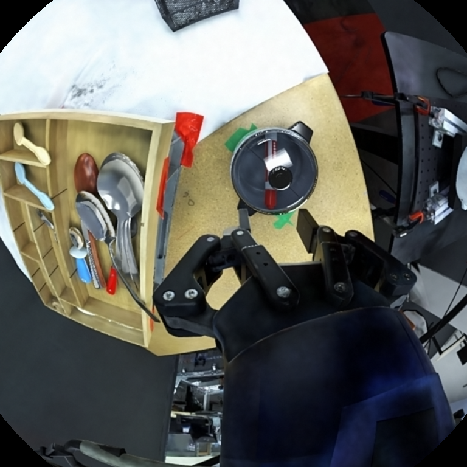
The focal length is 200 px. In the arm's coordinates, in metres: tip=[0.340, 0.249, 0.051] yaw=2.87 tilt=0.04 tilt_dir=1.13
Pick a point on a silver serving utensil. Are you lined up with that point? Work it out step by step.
Silver serving utensil: pixel (131, 253)
Spot straight below the gripper: (259, 181)
Gap right in the picture ≈ -0.174 m
Gap up in the picture ≈ -0.071 m
Picture right, in the arm's axes = (cos(yaw), sin(yaw)) = (cos(2.87), sin(2.87)) = (-0.963, 0.268)
Picture up, in the arm's axes = (-sin(yaw), cos(yaw)) = (-0.268, -0.963)
Move = gap right * picture right + gap up * picture up = -0.174 * (-0.963, 0.268) + (-0.071) * (-0.268, -0.963) = (0.187, 0.022) m
Target = tip + move = (0.340, 0.249) + (0.187, 0.022) = (0.527, 0.271) m
Length of the move = sqrt(0.187^2 + 0.022^2) = 0.188 m
Lined up (within 0.02 m)? 0.188 >= 0.02, so no
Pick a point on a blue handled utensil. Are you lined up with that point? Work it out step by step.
Blue handled utensil: pixel (86, 276)
Spot straight below the gripper: (259, 181)
Gap right in the picture ≈ -0.295 m
Gap up in the picture ≈ -0.129 m
Picture right, in the arm's axes = (cos(yaw), sin(yaw)) = (cos(2.87), sin(2.87)) = (-0.963, 0.268)
Picture up, in the arm's axes = (-sin(yaw), cos(yaw)) = (-0.268, -0.963)
Move = gap right * picture right + gap up * picture up = -0.295 * (-0.963, 0.268) + (-0.129) * (-0.268, -0.963) = (0.319, 0.045) m
Target = tip + move = (0.340, 0.249) + (0.319, 0.045) = (0.659, 0.294) m
Length of the move = sqrt(0.319^2 + 0.045^2) = 0.322 m
Lined up (within 0.02 m)? 0.322 >= 0.02, so no
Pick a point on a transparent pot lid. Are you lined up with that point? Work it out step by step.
Transparent pot lid: pixel (282, 170)
Spot straight below the gripper: (259, 181)
Gap right in the picture ≈ 0.027 m
Gap up in the picture ≈ 0.018 m
Picture right, in the arm's axes = (cos(yaw), sin(yaw)) = (cos(2.87), sin(2.87)) = (-0.963, 0.268)
Picture up, in the arm's axes = (-sin(yaw), cos(yaw)) = (-0.268, -0.963)
Move = gap right * picture right + gap up * picture up = 0.027 * (-0.963, 0.268) + 0.018 * (-0.268, -0.963) = (-0.031, -0.010) m
Target = tip + move = (0.340, 0.249) + (-0.031, -0.010) = (0.309, 0.239) m
Length of the move = sqrt((-0.031)^2 + (-0.010)^2) = 0.033 m
Lined up (within 0.02 m)? 0.033 >= 0.02, so no
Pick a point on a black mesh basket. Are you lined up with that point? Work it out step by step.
Black mesh basket: pixel (166, 18)
Spot straight below the gripper: (259, 181)
Gap right in the picture ≈ -0.115 m
Gap up in the picture ≈ 0.244 m
Picture right, in the arm's axes = (cos(yaw), sin(yaw)) = (cos(2.87), sin(2.87)) = (-0.963, 0.268)
Picture up, in the arm's axes = (-sin(yaw), cos(yaw)) = (-0.268, -0.963)
Move = gap right * picture right + gap up * picture up = -0.115 * (-0.963, 0.268) + 0.244 * (-0.268, -0.963) = (0.045, -0.266) m
Target = tip + move = (0.340, 0.249) + (0.045, -0.266) = (0.385, -0.017) m
Length of the move = sqrt(0.045^2 + (-0.266)^2) = 0.270 m
Lined up (within 0.02 m)? 0.270 >= 0.02, so no
